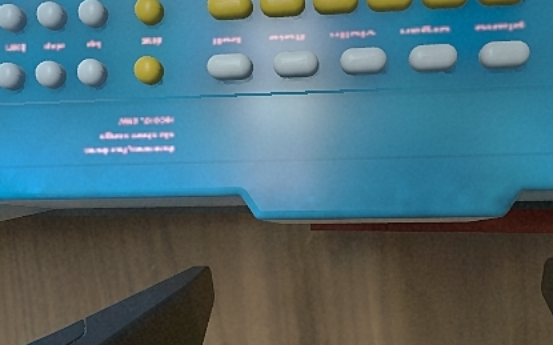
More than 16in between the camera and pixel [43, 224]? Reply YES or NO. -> NO.
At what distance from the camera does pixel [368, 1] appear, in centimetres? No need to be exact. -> 10
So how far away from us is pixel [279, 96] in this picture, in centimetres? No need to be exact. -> 10
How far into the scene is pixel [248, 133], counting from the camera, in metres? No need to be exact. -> 0.10
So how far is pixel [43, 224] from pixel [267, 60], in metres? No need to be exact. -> 0.15
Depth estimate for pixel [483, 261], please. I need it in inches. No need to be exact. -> 7
